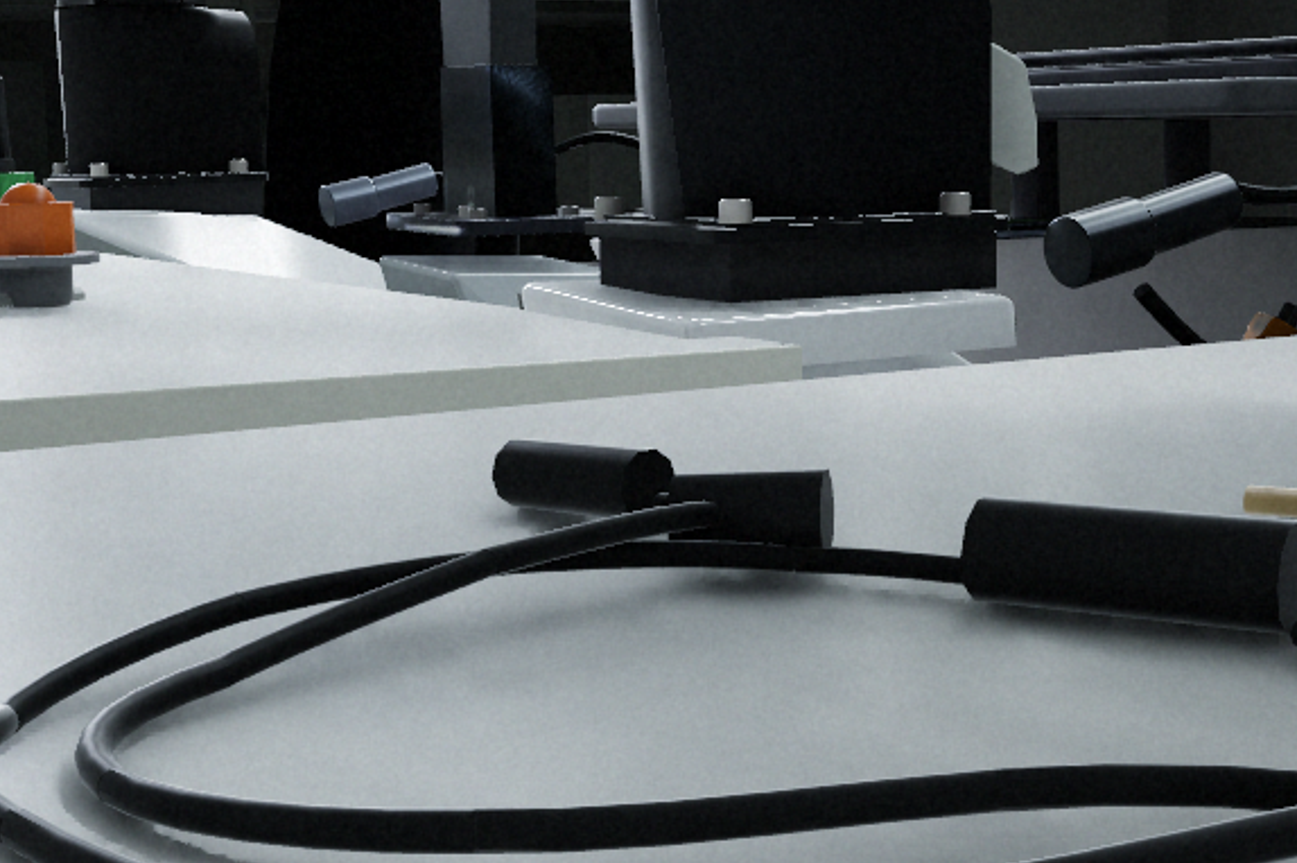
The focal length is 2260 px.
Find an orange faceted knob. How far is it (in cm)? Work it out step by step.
Position in the image: (41, 231)
Endpoints: (2, 194), (52, 307)
Size in pixels = sqrt((52 - 2)**2 + (307 - 194)**2) = 124 px
Actual size ~ 3.7 cm
Distance from the camera = focal length * actual size / size in pixels = 2260 * 3.7 / 124 = 67.4 cm
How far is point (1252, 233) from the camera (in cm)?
98.9
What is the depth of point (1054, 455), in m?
0.37
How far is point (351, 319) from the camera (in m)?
0.64
